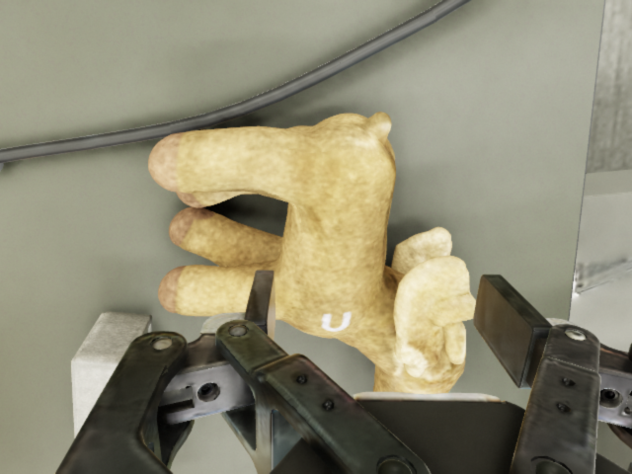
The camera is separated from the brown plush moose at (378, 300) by 8.8 inches.
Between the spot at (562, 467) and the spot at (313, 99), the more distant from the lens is the spot at (313, 99).
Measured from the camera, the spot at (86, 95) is 8.8 inches away.
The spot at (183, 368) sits 4.3 inches from the camera.
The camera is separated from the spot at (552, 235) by 10.4 inches.
